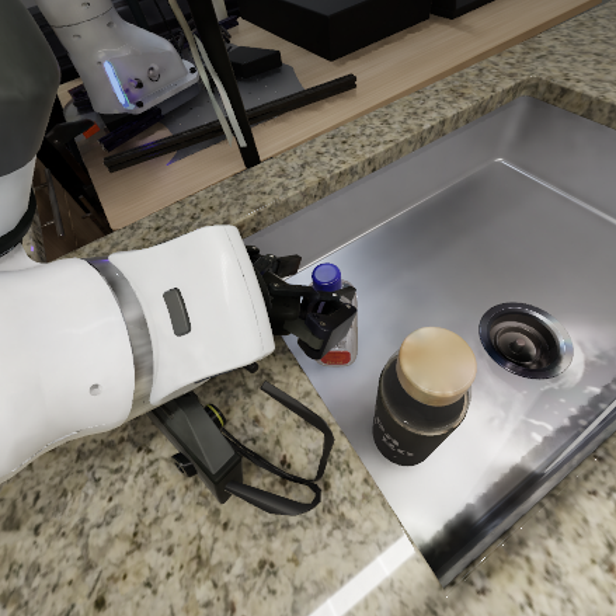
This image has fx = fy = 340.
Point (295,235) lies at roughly 51 centimeters from the camera.
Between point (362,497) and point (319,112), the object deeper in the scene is point (319,112).
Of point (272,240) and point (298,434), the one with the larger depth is point (272,240).
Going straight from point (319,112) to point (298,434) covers 57 centimeters.
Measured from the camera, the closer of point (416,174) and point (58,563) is point (58,563).
